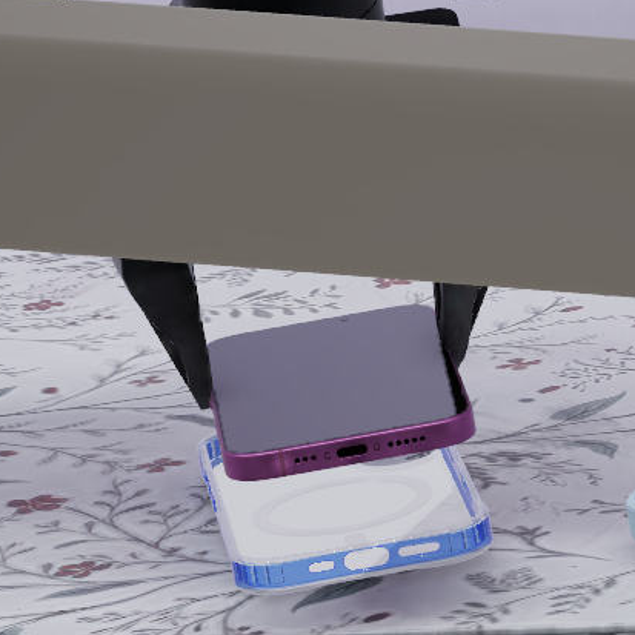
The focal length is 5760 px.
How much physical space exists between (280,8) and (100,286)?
476 mm

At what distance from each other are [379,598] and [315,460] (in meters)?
0.07

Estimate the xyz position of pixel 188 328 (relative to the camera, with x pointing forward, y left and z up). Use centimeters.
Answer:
(164.9, 3.7, -0.3)

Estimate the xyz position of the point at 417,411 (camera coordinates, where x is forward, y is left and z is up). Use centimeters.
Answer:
(161.3, -2.8, -2.6)

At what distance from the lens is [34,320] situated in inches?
79.47

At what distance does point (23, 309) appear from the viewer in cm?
203.5

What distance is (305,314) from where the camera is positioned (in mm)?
1977

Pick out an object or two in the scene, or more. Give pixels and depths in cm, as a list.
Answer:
- purple phone [288, 423]: 162.4 cm

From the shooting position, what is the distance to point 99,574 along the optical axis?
5.622 ft

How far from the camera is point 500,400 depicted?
1.84m

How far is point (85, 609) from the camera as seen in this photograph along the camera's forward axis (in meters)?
1.68

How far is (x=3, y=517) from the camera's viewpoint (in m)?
1.78

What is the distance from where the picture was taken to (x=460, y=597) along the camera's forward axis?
5.395 ft
